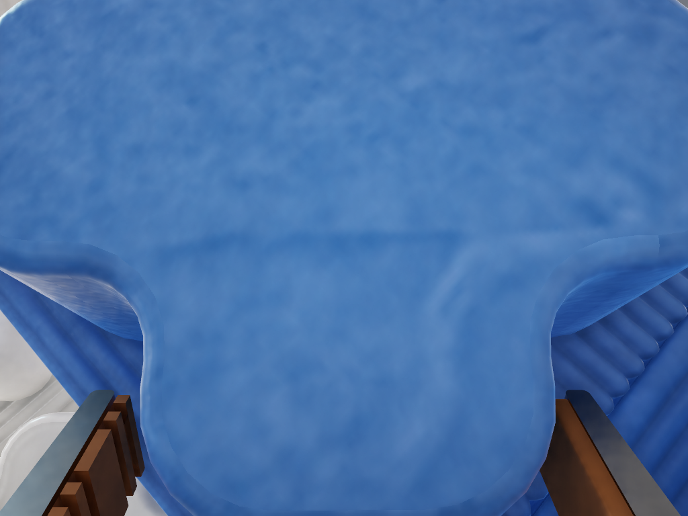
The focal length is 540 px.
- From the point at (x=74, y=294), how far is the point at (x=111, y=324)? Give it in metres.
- That's roughly 0.022 m.
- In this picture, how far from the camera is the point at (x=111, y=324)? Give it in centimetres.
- The point at (x=111, y=324) sits about 11.4 cm away.
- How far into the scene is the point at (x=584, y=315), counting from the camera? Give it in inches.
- Somewhere near 4.3 in.
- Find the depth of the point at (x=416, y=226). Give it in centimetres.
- 8.3 cm from the camera.
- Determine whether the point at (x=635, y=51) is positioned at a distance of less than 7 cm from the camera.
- nope
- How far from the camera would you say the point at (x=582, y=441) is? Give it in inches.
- Estimated at 3.2 in.
